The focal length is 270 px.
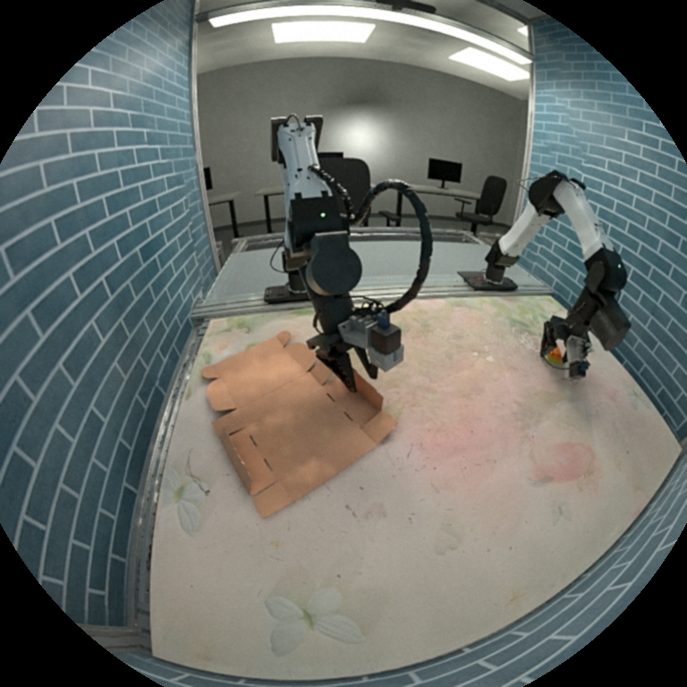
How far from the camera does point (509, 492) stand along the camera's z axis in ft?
0.952

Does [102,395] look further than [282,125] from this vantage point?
No

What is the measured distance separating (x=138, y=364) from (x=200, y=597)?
39.1 cm

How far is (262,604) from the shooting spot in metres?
0.191

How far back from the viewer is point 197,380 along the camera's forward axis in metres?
0.464

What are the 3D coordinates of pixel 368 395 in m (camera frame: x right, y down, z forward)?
(0.041, 0.084, 0.421)

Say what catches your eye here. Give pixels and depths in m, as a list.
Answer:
- brown cardboard box [275,385]: 0.443 m

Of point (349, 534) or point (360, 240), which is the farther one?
point (360, 240)

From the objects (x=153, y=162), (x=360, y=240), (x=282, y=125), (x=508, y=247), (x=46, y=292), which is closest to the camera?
(x=46, y=292)

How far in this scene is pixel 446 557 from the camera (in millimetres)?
234

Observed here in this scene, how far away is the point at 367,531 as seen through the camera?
0.271 metres

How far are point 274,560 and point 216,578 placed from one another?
0.082 metres

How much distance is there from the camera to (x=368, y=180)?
1.823m

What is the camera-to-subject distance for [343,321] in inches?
14.37

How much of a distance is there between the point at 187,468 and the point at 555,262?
1.209 meters

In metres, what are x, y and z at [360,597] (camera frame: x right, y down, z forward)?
(0.019, 0.287, 0.204)

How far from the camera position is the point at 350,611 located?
0.624 feet

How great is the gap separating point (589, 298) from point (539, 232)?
0.648 meters
